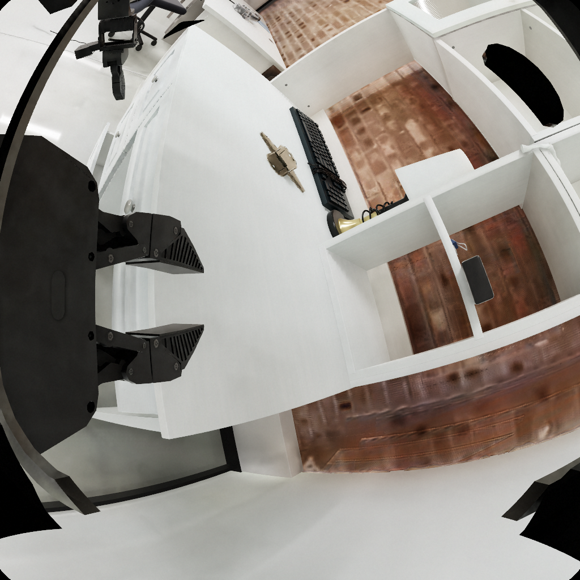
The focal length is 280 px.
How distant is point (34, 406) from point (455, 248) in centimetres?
57.3

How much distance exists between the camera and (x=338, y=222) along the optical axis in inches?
27.19

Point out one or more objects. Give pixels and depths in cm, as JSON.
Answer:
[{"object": "black keyboard", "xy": [330, 179], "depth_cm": 77.2}, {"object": "black case", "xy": [483, 290], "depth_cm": 34.2}, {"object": "white desk drawer", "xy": [114, 152], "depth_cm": 63.6}]

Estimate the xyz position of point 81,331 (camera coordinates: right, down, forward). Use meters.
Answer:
(-0.061, 0.012, 0.065)

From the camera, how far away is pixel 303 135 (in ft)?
2.53

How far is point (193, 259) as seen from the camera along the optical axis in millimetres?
187

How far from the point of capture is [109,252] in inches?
3.76

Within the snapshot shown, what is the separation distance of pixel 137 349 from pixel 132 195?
390 millimetres

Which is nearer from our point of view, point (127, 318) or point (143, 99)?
point (127, 318)

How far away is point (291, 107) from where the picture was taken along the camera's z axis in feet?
2.69

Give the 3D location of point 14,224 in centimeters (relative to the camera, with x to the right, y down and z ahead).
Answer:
(-6.3, -1.5, 4.0)

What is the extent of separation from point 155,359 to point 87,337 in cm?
6.9

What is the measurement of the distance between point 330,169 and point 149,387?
2.515 ft

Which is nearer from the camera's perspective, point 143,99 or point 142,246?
point 142,246

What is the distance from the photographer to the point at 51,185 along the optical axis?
0.05m

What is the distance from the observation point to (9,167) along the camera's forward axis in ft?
0.03

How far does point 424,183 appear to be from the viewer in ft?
1.72

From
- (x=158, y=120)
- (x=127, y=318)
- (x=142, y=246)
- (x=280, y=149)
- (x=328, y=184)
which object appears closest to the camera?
(x=142, y=246)
